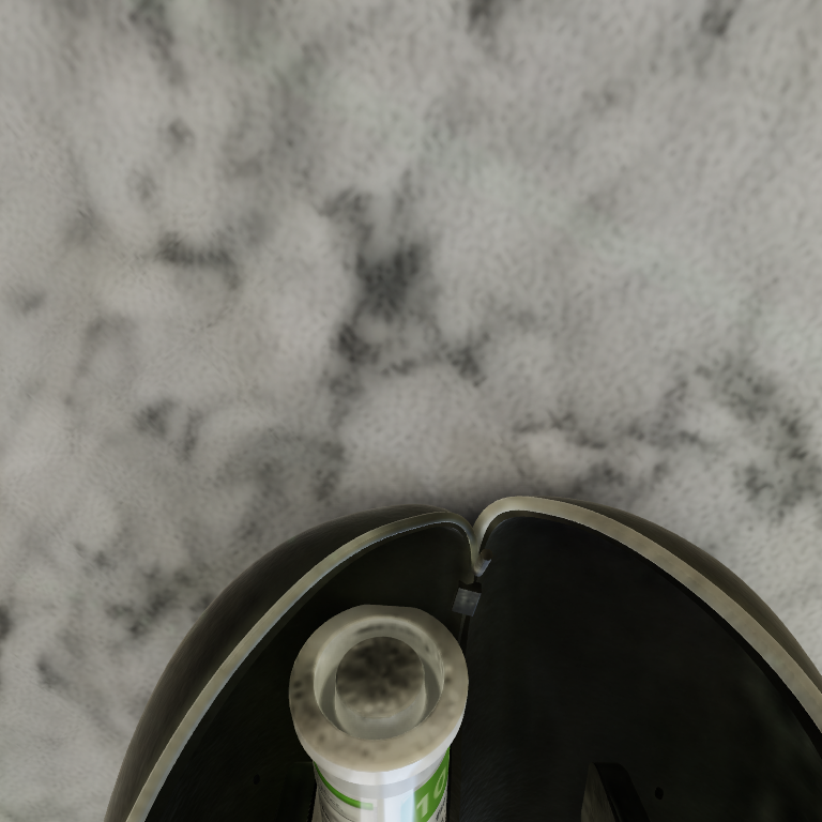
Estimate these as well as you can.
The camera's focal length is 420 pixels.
- Which way to the point at [297, 445] from the tool tip, left or right?
- left
- Please report the distance between the fingertips and the point at [216, 153]. Use cm.
- 13.8 centimeters
- Distance from the jaw tips to the point at [297, 445] along the approach axis? Use cm.
- 2.0 centimeters
- My camera shows the point at [415, 50]; should I move up or down in this frame to point straight at it?
- up
- Gripper-frame vertical error to the point at [297, 445]? Use cm.
- up by 7.0 centimeters
- How far ahead of the fingertips is the point at [415, 50], measured along the gripper's pointing direction? Use cm.
- 2.0 centimeters
